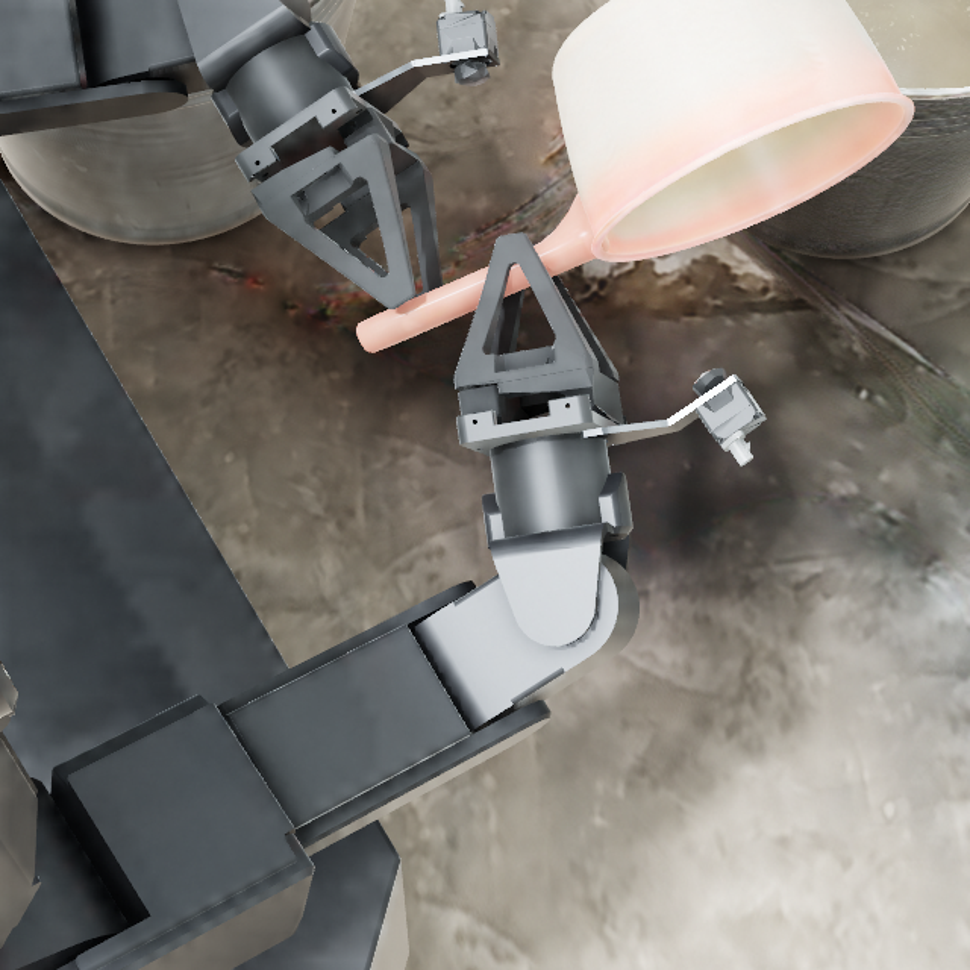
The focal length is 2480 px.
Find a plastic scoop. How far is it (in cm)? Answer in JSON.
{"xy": [710, 150], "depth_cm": 112.3}
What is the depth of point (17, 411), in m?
1.35
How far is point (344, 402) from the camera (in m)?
1.63
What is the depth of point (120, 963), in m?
1.06
